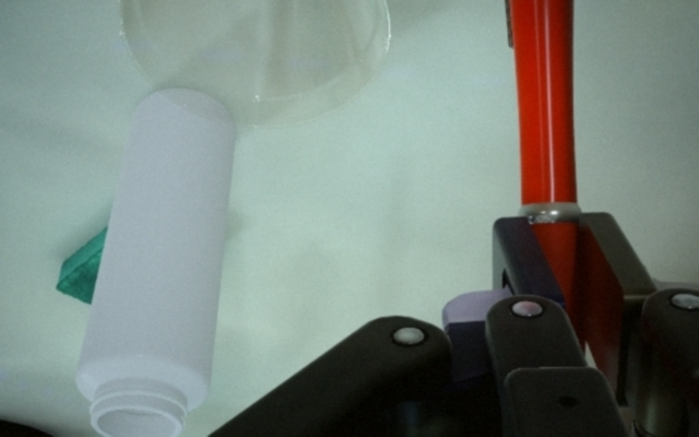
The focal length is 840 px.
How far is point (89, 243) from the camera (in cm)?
51.0
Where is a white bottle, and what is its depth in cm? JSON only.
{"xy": [167, 342], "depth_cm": 32.7}
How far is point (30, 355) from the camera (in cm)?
62.2
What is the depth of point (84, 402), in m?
0.68
